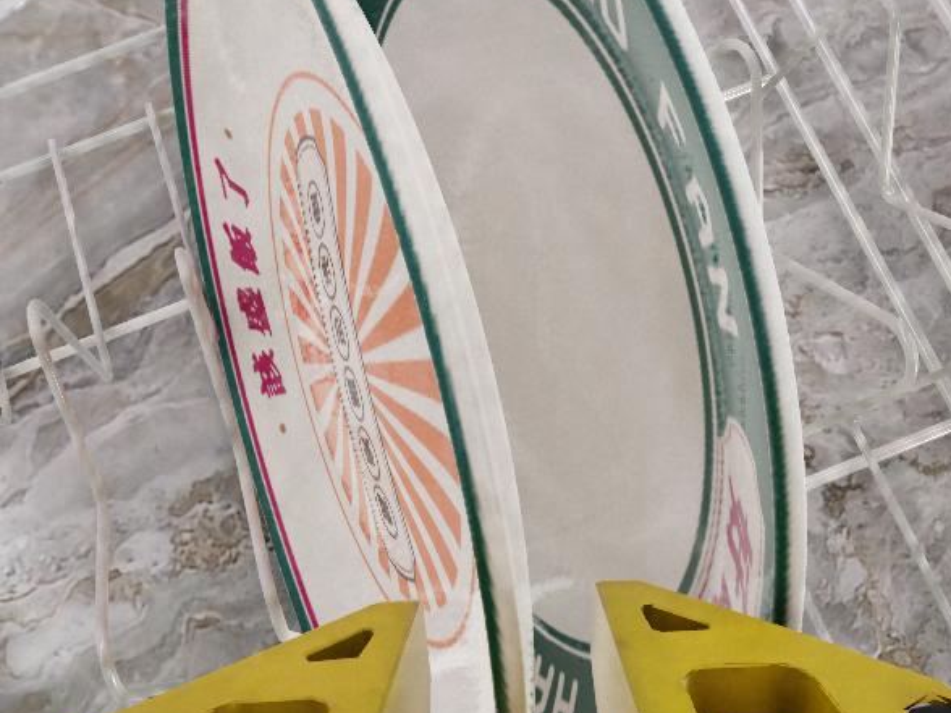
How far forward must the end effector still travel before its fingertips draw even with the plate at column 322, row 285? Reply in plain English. That'd be 3.4 inches.
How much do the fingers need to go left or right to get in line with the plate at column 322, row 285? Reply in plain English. About 1.4 inches left, I think.
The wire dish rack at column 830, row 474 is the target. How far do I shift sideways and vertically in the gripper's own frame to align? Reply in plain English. Go 3.3 inches right and 2.2 inches down.
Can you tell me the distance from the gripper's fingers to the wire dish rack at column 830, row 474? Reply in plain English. roughly 5.6 inches
